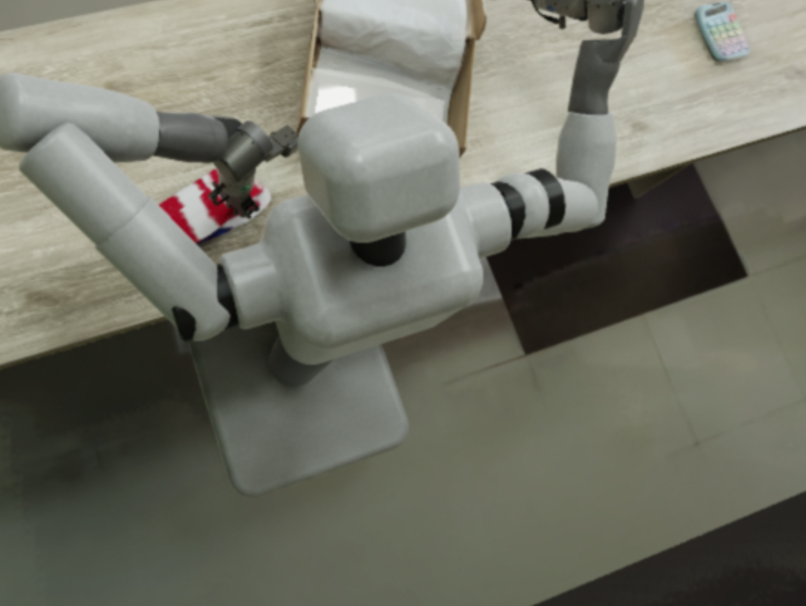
Measured end to end, the light blue calculator seen at (724, 34) is approximately 0.13 m.
In this image, the depth of the white sheet seen at (420, 34) is roughly 1.44 m.
Seen from the camera, the light blue calculator seen at (724, 34) lies at a depth of 1.67 m.
